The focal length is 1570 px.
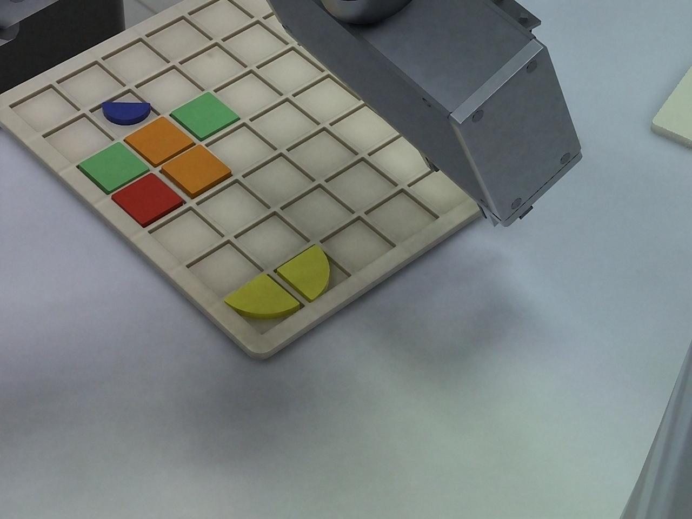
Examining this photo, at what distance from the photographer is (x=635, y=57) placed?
877 millimetres

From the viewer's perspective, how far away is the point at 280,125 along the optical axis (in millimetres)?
821

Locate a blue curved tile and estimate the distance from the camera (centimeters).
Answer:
[122,113], 81.6 centimeters

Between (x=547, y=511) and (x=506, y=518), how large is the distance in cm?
1.8

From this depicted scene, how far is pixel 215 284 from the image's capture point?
0.746 meters

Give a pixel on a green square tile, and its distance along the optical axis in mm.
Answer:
(213, 114), 818 mm

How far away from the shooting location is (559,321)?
745 millimetres

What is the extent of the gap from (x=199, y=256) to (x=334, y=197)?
0.256ft

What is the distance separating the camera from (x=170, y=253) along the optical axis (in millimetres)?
753

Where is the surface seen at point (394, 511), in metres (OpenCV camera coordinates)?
(0.021, 0.107, 0.670)

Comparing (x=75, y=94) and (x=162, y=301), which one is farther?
(x=75, y=94)

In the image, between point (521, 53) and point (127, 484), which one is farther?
point (127, 484)

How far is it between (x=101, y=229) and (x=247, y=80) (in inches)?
5.04

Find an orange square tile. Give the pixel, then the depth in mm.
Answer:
[164,147], 800 mm

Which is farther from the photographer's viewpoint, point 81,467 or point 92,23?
point 92,23

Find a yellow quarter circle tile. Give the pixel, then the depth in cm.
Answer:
(307,266), 75.0 cm

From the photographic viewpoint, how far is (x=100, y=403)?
0.701 meters

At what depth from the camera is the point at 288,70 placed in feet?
2.791

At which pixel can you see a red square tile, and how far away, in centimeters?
[144,205], 77.2 centimeters

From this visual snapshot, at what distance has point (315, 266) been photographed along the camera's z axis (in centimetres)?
75.0

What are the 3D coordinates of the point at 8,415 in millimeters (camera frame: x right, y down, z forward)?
(-149, 69, 694)

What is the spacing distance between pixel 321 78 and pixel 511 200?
0.252 metres
